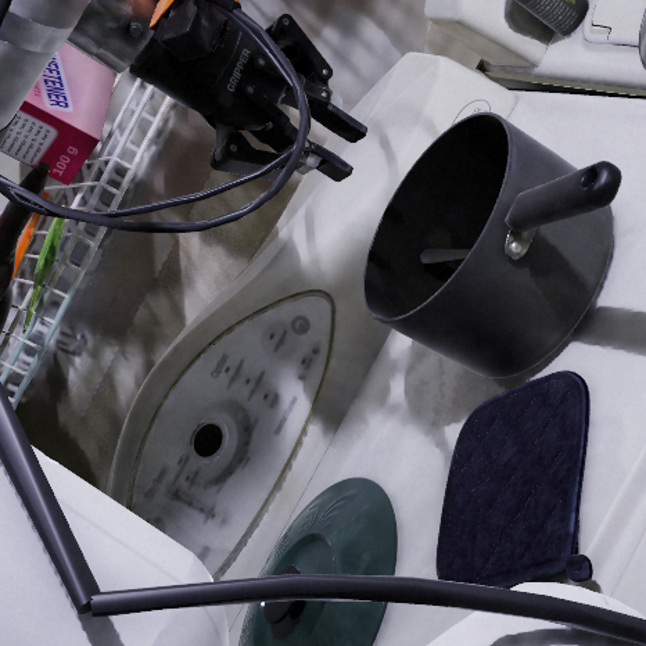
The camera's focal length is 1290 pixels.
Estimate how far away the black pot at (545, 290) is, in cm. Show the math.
Real span ~ 17.7 cm
Edge pixels: (439, 354), (543, 145)
Span in the image = sqrt((543 - 439)**2 + (354 - 145)**2) = 233 px
Depth = focal length * real span / span in the image = 1290 * 17.7 / 233 = 98.0 cm
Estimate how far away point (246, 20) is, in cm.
78.3
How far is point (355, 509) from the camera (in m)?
1.108
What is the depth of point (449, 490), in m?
1.009
